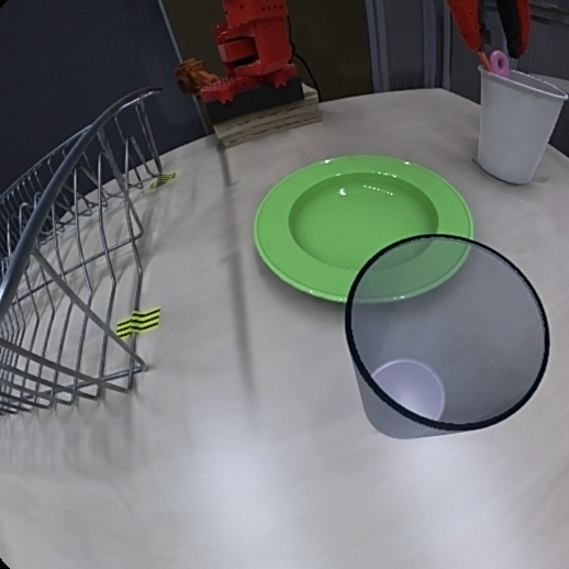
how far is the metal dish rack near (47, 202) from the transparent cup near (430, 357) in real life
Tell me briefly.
Around 0.152 meters, point to point.

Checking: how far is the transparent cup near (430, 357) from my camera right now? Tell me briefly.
That's 0.101 meters.

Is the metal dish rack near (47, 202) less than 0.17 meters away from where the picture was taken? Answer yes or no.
yes

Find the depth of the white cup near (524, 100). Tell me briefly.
Depth: 0.104 meters.

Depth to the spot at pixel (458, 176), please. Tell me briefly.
0.178 meters, roughly.

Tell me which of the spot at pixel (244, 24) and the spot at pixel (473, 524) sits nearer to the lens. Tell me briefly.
The spot at pixel (473, 524), I think.

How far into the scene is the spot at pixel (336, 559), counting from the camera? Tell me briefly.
0.068 meters.

